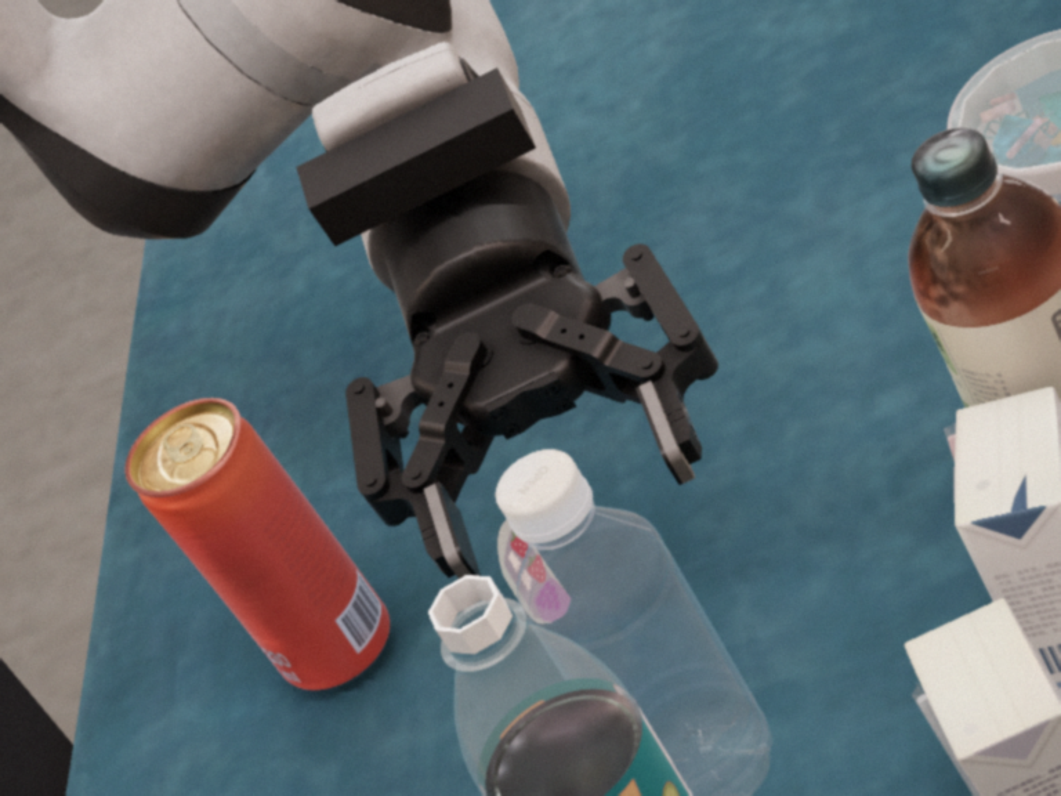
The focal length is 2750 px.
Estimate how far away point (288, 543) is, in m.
1.197
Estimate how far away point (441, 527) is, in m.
1.055
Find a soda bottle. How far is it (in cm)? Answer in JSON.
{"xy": [569, 702], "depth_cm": 90.7}
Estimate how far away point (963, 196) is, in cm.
101.5
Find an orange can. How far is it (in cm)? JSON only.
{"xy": [318, 586], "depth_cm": 121.6}
